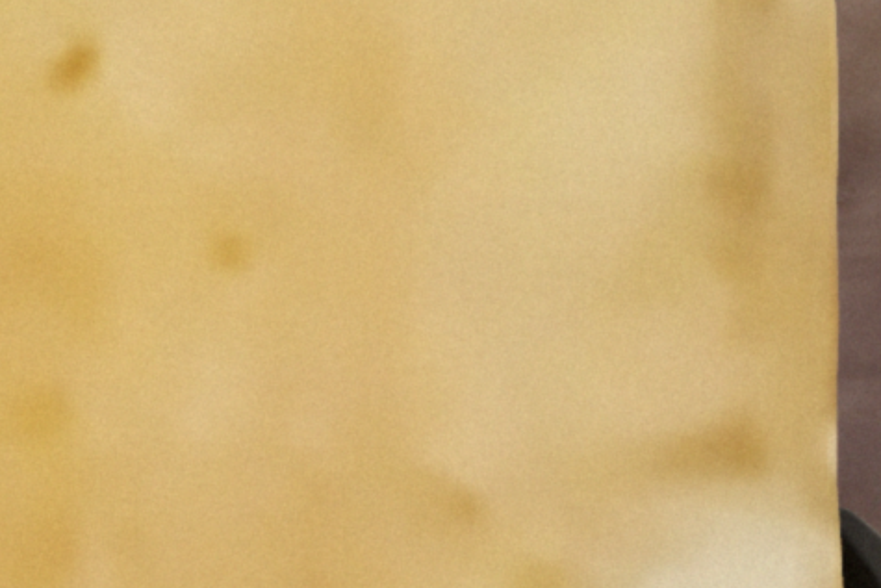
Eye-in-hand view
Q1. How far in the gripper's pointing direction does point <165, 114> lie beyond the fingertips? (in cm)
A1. 0.6 centimetres

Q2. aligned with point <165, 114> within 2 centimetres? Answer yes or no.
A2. No

